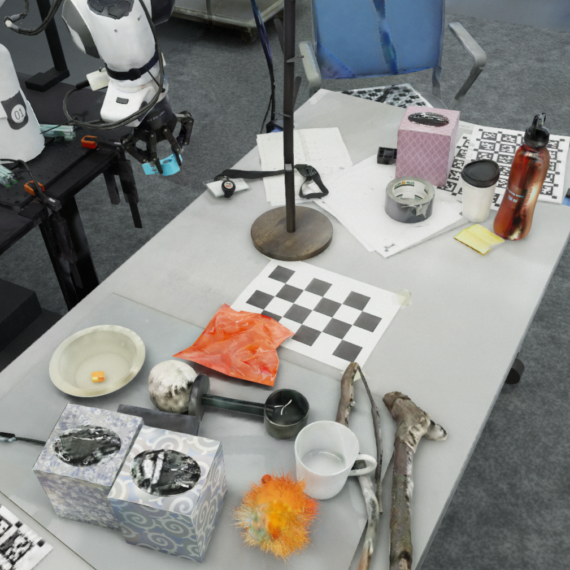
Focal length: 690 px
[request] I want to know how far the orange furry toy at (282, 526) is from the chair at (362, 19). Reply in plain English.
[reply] My estimate is 1.93 metres.
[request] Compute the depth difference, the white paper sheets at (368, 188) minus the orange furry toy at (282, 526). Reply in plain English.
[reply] By about 0.67 metres.
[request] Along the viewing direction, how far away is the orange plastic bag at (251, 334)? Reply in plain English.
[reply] I'd say 1.21 metres.
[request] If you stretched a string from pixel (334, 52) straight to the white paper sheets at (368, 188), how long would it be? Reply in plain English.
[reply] approx 1.01 metres
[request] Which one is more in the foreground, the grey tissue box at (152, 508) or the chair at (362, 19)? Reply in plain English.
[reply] It's the grey tissue box.
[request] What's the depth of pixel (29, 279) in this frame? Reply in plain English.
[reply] Looks like 2.49 metres.
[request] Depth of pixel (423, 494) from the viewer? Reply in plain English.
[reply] 0.99 metres from the camera.
